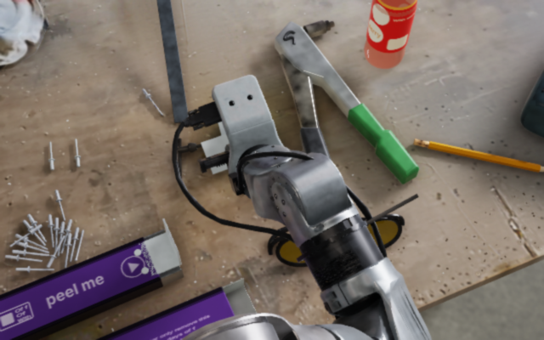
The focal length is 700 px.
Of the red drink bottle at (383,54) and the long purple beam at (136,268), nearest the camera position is the long purple beam.
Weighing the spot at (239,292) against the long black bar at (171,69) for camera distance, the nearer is the spot at (239,292).
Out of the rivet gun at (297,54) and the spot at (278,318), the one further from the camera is the rivet gun at (297,54).
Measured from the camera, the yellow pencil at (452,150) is 839 millimetres away.
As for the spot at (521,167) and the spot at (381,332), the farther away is the spot at (521,167).
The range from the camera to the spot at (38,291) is 728 millimetres.
